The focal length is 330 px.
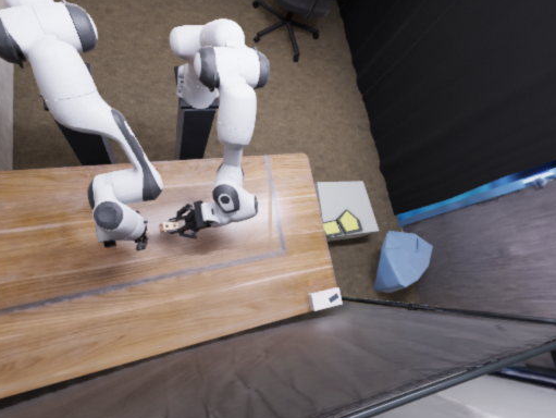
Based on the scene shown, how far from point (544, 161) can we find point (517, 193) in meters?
0.248

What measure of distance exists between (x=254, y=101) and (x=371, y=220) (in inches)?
66.49

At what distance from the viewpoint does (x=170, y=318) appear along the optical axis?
1240 mm

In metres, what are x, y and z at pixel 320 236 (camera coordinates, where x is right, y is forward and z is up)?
(0.200, 1.522, -0.129)

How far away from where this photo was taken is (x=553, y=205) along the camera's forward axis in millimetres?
1663

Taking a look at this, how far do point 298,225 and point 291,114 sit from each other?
1469 millimetres

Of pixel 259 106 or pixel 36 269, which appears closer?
pixel 36 269

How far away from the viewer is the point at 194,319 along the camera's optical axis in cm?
126.4

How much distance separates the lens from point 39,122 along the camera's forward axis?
2.081 meters

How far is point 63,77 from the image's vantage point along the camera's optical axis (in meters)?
0.714

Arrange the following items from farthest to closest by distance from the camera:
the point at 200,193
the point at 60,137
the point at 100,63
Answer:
1. the point at 100,63
2. the point at 60,137
3. the point at 200,193

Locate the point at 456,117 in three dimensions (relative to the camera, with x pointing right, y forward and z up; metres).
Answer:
(1.158, 2.071, 0.597)

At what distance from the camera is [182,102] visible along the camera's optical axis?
145.2 centimetres

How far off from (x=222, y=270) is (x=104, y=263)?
0.427 m

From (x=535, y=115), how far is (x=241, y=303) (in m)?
1.747

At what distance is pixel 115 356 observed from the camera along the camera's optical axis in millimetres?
1157

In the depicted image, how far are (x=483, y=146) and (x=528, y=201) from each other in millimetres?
403

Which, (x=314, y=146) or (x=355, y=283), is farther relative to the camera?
(x=314, y=146)

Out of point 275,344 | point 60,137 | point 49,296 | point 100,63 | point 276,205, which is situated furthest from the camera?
point 100,63

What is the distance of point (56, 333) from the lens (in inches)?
44.17

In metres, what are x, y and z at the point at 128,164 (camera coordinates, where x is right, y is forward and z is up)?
(-0.597, 1.333, 0.178)

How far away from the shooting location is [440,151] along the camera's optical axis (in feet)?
7.330

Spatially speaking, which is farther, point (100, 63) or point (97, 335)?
point (100, 63)
